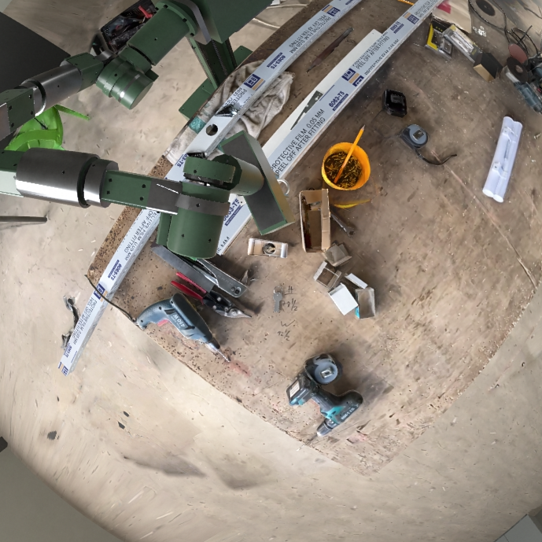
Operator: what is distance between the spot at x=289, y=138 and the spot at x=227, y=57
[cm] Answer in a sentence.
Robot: The vector from the spot at x=289, y=138 to the spot at x=227, y=57 has a length of 81.4 cm.
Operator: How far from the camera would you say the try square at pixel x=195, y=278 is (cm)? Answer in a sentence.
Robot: The distance from the camera to the try square at pixel x=195, y=278 is 73.5 cm.
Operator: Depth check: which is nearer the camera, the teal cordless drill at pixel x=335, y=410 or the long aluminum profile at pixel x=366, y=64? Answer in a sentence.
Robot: In the comparison between the teal cordless drill at pixel x=335, y=410 and the long aluminum profile at pixel x=366, y=64, the closer to the camera is the long aluminum profile.
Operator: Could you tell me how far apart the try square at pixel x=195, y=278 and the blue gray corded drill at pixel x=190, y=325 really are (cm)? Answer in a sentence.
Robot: The try square at pixel x=195, y=278 and the blue gray corded drill at pixel x=190, y=325 sit about 12.4 cm from each other.
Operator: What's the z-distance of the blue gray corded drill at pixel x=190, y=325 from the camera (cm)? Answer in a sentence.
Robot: The z-distance from the camera to the blue gray corded drill at pixel x=190, y=325 is 70.5 cm.
